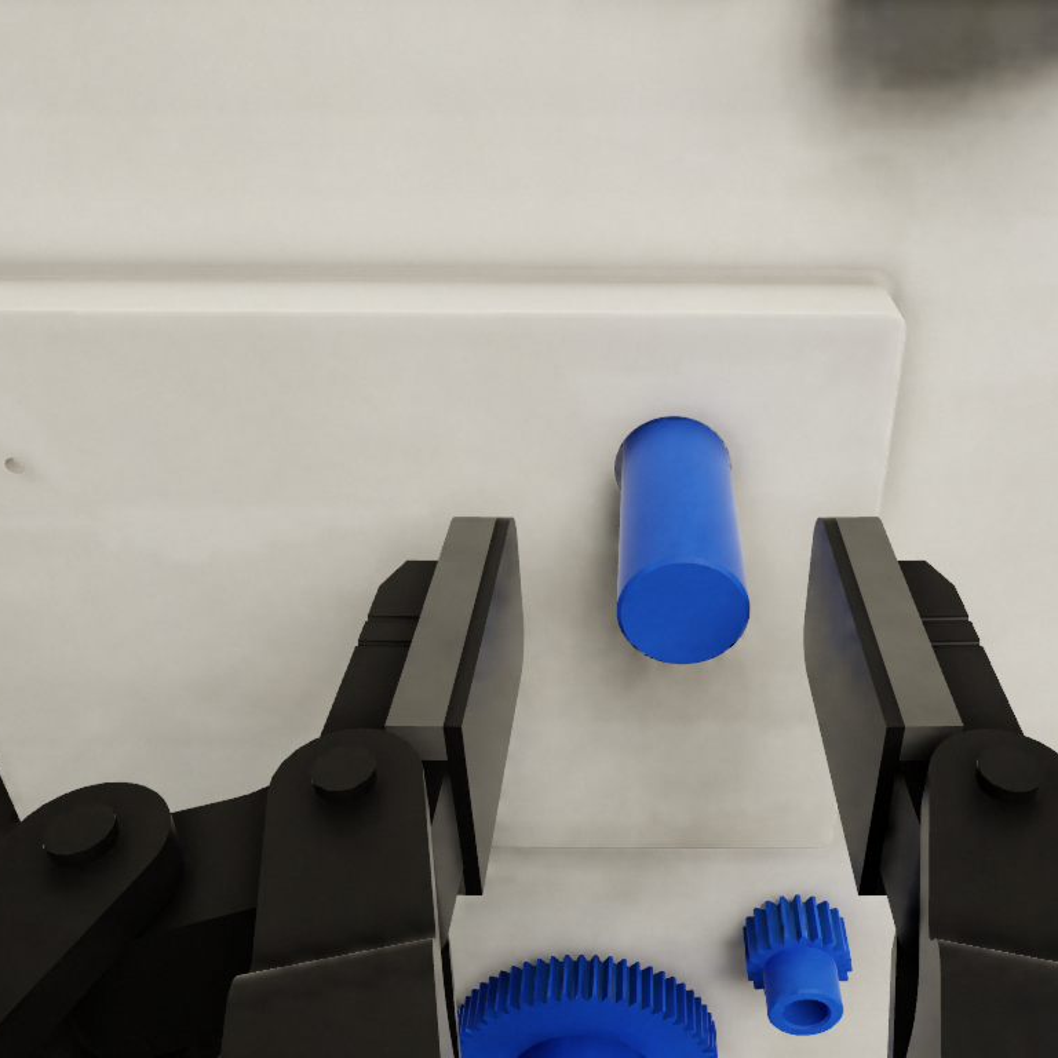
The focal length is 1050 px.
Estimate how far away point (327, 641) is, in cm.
17.1
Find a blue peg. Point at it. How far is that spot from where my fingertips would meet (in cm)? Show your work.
Where the fingertips would meet: at (665, 610), depth ≈ 12.2 cm
Blue peg: at (671, 485), depth ≈ 13.4 cm
Ahead = object depth - fingertip depth = 13.4 - 12.2 = 1.2 cm
Right of the fingertips ≈ 0.1 cm
Down from the fingertips ≈ -1.5 cm
Total distance = √(ahead² + right² + down²) = √(1.2² + 0.1² + (-1.5)²) = 1.9 cm
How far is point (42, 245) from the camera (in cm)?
15.0
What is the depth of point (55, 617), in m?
0.168
